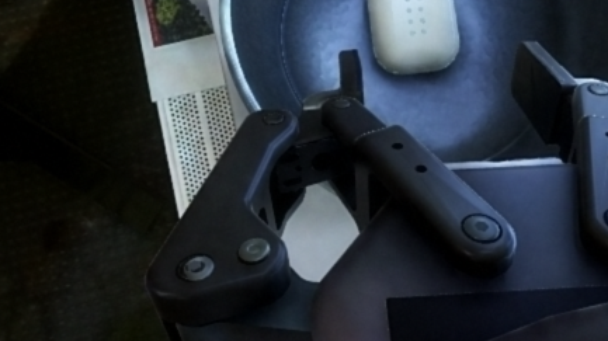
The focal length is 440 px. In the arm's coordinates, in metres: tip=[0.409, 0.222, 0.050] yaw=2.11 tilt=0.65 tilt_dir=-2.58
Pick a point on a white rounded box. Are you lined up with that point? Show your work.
White rounded box: pixel (419, 0)
Where the gripper would land, going straight down: (412, 90)
Offset right in the image ≈ 0.004 m
Offset up in the image ≈ 0.044 m
Image right, in the arm's axes = (cos(yaw), sin(yaw)) = (cos(2.11), sin(2.11)) = (-0.513, 0.858)
Image up, in the arm's axes = (-sin(yaw), cos(yaw)) = (-0.858, -0.513)
Move = offset right × image right + offset up × image up = 0.004 × (-0.513, 0.858) + 0.044 × (-0.858, -0.513) = (-0.040, -0.019) m
Target = tip + move = (0.409, 0.222) + (-0.040, -0.019) = (0.369, 0.203) m
Distance to move = √((-0.040)² + (-0.019)²) = 0.044 m
Lined up (within 0.02 m)? 0.044 ≥ 0.02, so no
